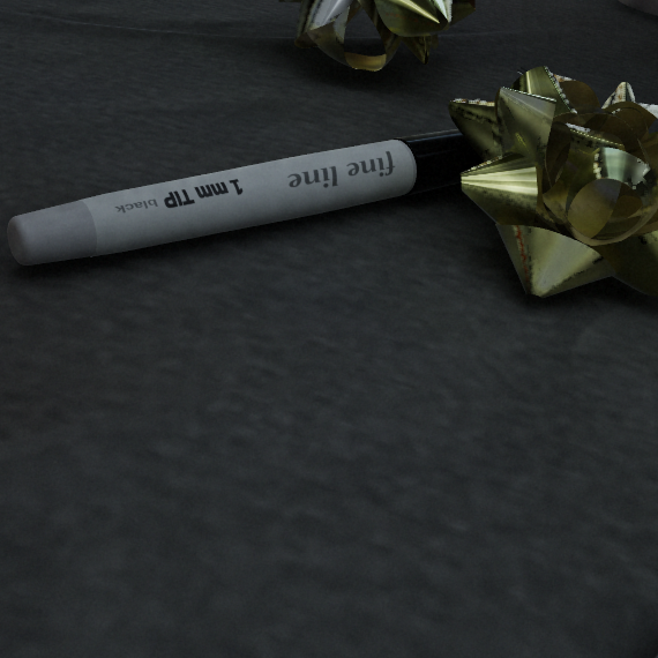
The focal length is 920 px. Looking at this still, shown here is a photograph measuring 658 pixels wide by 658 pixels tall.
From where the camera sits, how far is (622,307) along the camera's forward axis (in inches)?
6.68

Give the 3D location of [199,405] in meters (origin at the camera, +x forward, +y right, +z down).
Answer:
(0.130, -0.018, 0.011)

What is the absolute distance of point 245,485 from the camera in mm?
118

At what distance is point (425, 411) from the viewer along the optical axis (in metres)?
0.135

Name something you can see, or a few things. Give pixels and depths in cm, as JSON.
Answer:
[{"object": "gold bow", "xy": [596, 218], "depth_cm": 18.2}]

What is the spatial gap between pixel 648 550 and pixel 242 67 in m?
0.188

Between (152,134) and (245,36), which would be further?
(245,36)

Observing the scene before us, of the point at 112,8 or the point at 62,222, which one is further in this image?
the point at 112,8

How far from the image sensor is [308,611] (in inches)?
4.04

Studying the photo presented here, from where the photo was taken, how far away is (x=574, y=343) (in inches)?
6.17

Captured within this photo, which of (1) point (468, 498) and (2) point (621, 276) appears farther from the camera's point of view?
(2) point (621, 276)

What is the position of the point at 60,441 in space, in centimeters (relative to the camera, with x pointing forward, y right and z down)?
(12.0, -3.5, 1.4)

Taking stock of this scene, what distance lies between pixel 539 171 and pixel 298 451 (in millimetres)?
80

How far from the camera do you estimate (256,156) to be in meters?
0.207

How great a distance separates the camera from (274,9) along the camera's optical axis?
12.57 inches

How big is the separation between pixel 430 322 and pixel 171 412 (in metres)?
0.050

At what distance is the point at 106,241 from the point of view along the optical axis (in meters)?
0.154
